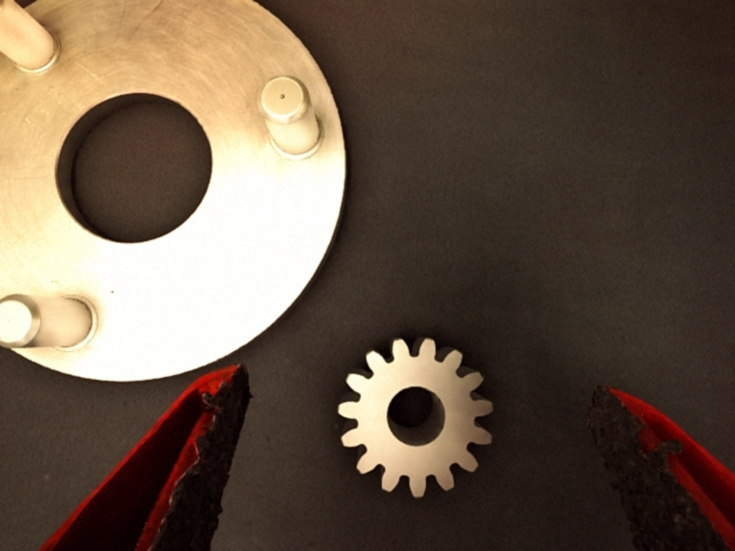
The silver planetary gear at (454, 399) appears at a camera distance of 13.3 centimeters.
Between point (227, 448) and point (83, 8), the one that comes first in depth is point (227, 448).
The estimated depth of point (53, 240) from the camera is 15.7 centimeters.
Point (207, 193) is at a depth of 15.9 centimeters.
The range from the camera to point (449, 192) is 16.6 centimeters.
